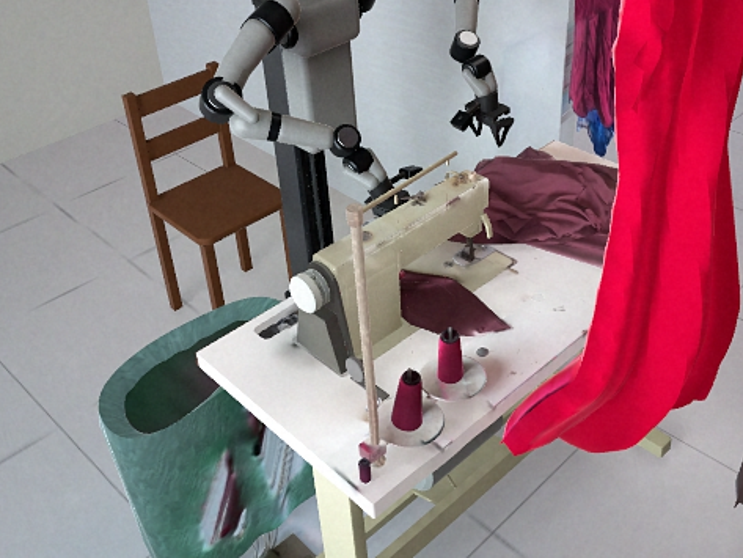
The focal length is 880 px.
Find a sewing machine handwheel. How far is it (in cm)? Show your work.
Pixel: (314, 288)
Edges: (301, 273), (318, 308)
Size in the image = sqrt((318 - 301)^2 + (308 - 273)^2) = 39 px
Physical size ≈ 7.4 cm
Depth = focal length * physical size / size in the image = 880 * 7.4 / 39 = 167.0 cm
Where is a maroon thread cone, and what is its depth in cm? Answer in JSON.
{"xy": [401, 415], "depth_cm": 150.9}
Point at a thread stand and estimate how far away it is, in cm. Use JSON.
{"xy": [369, 450], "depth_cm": 148.9}
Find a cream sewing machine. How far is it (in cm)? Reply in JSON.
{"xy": [432, 223], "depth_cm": 181.4}
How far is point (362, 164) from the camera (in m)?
1.943
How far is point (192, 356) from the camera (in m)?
2.101
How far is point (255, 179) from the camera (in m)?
2.987
